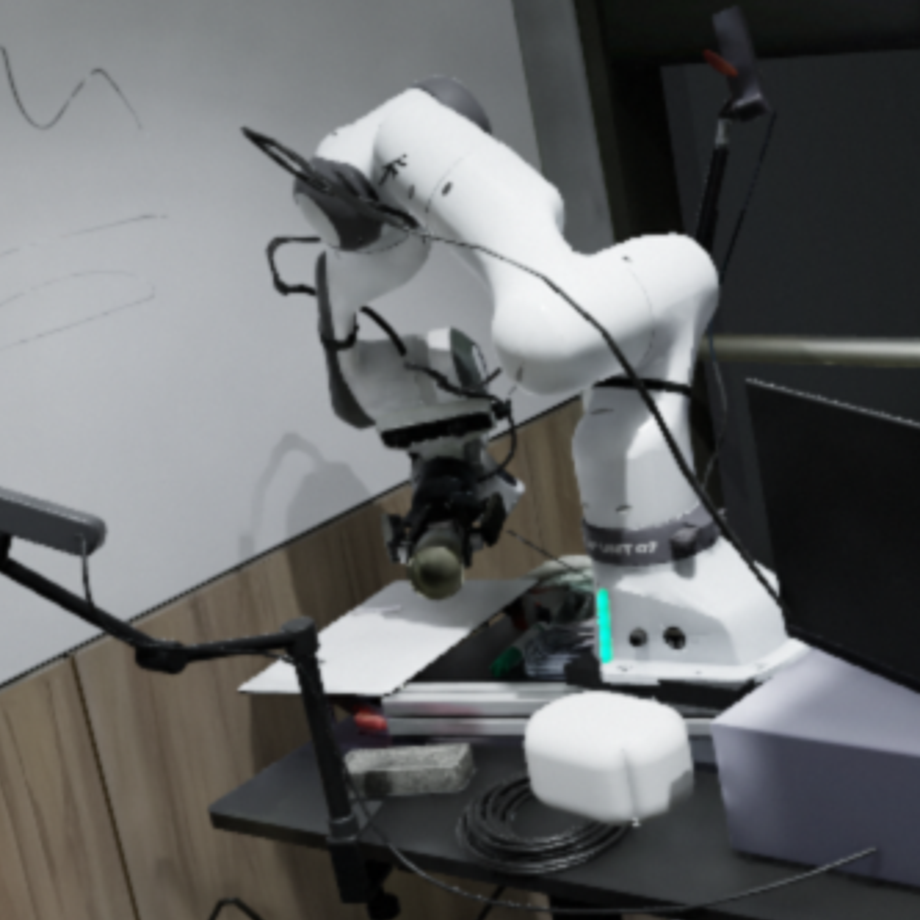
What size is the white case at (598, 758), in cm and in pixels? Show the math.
Actual size ~ 14.3 cm
Edge pixels: (528, 758), (690, 758)
Size in the image = 690 - 528 = 162 px
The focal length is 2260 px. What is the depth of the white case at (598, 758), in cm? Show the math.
Depth = focal length * actual size / size in the image = 2260 * 14.3 / 162 = 199.5 cm
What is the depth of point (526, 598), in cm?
242.9
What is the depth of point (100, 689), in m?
2.562
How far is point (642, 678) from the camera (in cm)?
210.7
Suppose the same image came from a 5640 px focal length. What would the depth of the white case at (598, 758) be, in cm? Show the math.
Depth = focal length * actual size / size in the image = 5640 * 14.3 / 162 = 497.9 cm
